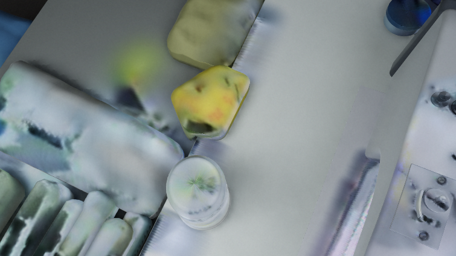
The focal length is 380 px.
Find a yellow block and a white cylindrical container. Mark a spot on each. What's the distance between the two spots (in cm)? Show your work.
Yellow block: pixel (211, 118), depth ≈ 68.0 cm
White cylindrical container: pixel (197, 180), depth ≈ 53.4 cm
Gap across the image ≈ 9.2 cm
Depth gap = 68.0 - 53.4 = 14.6 cm
Total distance = sqrt(gap across the image^2 + depth gap^2) = sqrt(9.2^2 + 14.6^2) = 17.3 cm
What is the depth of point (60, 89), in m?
0.771
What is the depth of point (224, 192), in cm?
53.6
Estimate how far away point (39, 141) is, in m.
0.742
